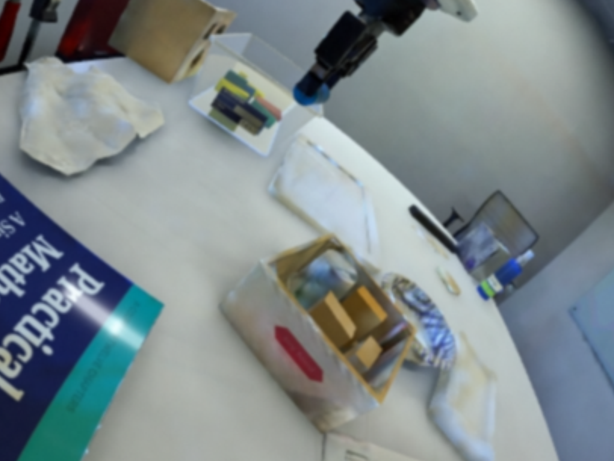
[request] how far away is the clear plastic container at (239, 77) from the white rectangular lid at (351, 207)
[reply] Approximately 11.8 inches.
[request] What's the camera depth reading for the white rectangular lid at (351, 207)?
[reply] Approximately 24.7 inches.
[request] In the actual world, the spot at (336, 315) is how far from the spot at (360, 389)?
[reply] Approximately 2.4 inches.
